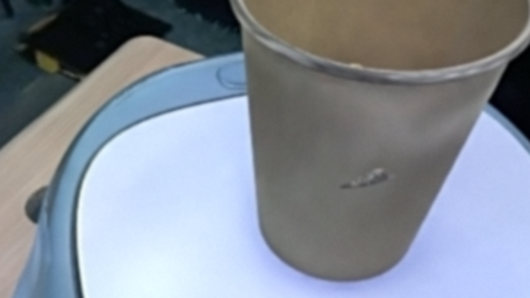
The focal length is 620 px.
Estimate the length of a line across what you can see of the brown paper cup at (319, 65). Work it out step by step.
Actual size ~ 6.1 cm
Edge pixels: (238, 18), (461, 149)
Apparent size = sqrt((461 - 238)**2 + (149 - 18)**2) = 259 px
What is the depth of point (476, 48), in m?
0.16
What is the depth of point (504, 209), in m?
0.21
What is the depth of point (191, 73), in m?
0.27
